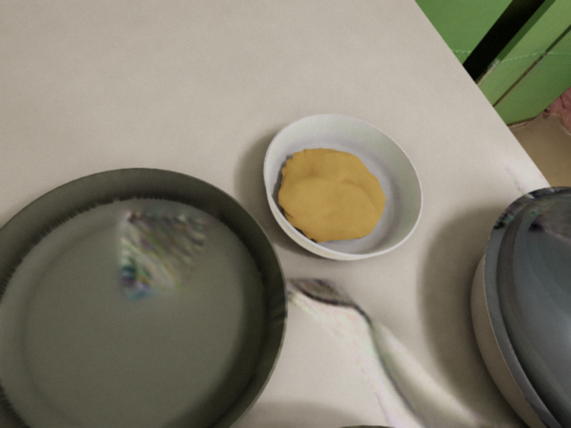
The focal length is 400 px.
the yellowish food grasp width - 10 centimeters
